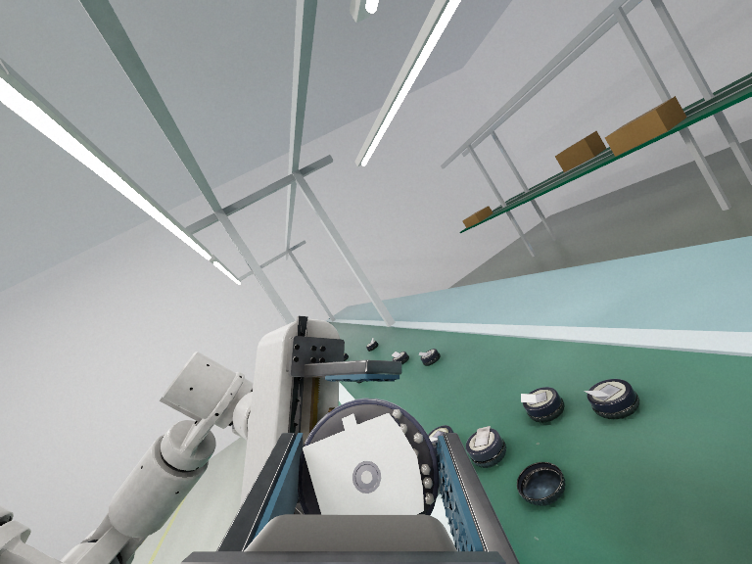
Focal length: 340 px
the dark round cover at (545, 485) approach-axis distance ahead of gripper (centimeters): 24.8
the dark round cover at (545, 485) left-right relation to gripper: right
